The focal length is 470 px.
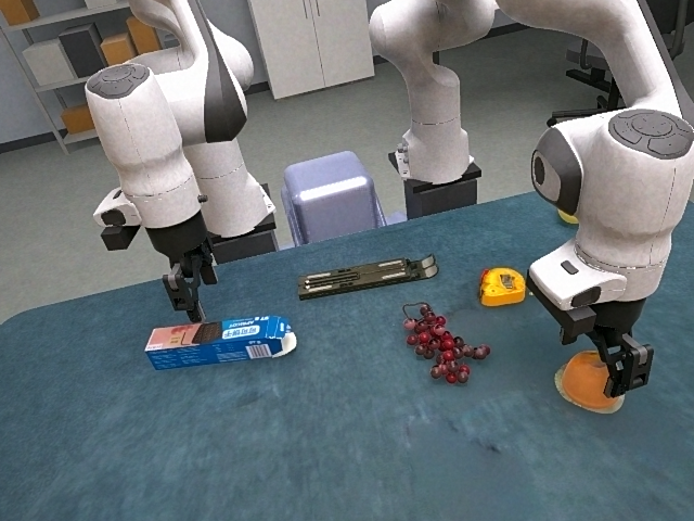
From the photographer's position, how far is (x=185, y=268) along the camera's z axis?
63.9cm

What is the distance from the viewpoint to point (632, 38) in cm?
52.1

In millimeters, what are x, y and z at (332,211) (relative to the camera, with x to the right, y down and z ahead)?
(-36, -121, 1165)

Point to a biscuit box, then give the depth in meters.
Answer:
(200, 338), 0.765 meters

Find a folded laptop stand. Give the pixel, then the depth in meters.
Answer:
(375, 276), 0.870 meters

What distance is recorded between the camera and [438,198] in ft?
3.691

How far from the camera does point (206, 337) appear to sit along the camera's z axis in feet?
2.509

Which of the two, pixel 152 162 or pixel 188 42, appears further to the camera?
pixel 188 42

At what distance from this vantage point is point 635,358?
0.515 meters

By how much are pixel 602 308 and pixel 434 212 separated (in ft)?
2.140

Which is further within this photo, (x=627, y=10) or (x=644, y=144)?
(x=627, y=10)

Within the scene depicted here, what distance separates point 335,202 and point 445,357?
0.570m

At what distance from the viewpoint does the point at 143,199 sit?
0.568 metres

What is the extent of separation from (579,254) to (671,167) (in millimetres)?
128

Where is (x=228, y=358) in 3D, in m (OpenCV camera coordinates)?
(-0.194, 0.160, 0.773)

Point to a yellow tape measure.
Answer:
(501, 280)

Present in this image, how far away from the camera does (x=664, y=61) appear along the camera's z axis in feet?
1.688

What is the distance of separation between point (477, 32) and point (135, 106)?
28.22 inches

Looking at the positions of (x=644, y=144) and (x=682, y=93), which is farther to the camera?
(x=682, y=93)

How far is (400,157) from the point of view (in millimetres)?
1227
